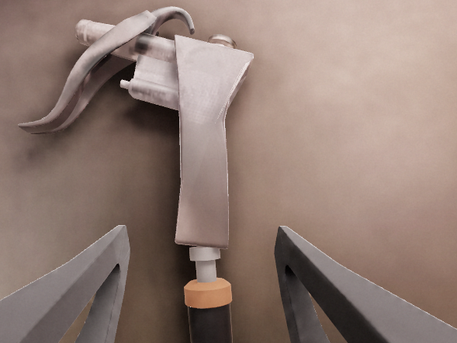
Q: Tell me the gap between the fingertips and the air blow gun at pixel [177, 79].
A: 8cm
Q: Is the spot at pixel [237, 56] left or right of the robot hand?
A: Right
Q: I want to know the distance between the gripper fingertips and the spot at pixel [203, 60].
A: 8cm
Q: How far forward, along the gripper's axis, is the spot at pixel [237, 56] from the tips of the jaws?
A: 6cm
